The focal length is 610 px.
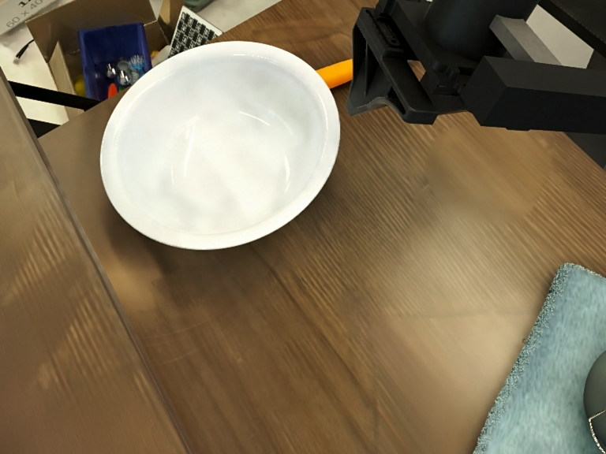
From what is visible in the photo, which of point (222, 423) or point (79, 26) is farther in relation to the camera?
point (79, 26)

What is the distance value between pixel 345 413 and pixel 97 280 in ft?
0.703

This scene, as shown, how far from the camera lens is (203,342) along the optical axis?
516 mm

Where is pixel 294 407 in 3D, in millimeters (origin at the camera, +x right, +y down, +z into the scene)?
(-7, 143, 483)

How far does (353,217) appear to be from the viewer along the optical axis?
1.800 feet

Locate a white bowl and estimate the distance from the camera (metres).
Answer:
[175, 173], 0.583 metres

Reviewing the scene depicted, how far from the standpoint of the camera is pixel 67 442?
0.365 metres

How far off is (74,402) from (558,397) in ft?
1.081

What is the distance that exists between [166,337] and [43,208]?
0.154 m

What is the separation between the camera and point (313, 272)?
20.89 inches

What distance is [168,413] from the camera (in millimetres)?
363

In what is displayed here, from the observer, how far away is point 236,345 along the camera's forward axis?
0.511 metres

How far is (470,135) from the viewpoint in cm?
56.9

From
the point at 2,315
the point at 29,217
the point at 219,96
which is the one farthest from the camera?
the point at 219,96

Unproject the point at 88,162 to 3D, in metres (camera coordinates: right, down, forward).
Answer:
(-0.215, -0.065, 0.612)

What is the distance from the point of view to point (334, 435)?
470 millimetres

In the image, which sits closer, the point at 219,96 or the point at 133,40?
the point at 219,96

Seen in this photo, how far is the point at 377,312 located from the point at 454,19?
0.806 ft
